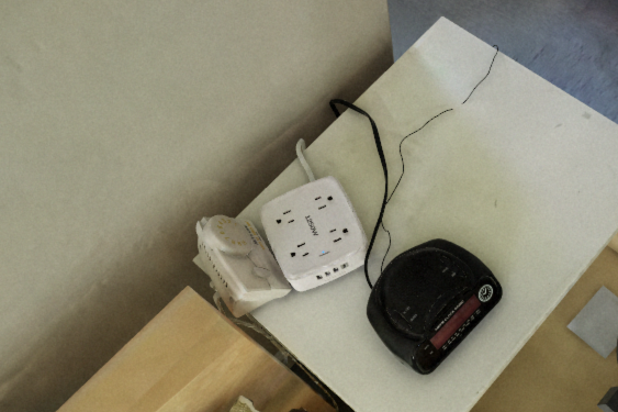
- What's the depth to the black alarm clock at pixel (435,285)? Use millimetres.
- About 653 millimeters.
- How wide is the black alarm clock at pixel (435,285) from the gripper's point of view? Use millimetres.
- About 136 millimeters.
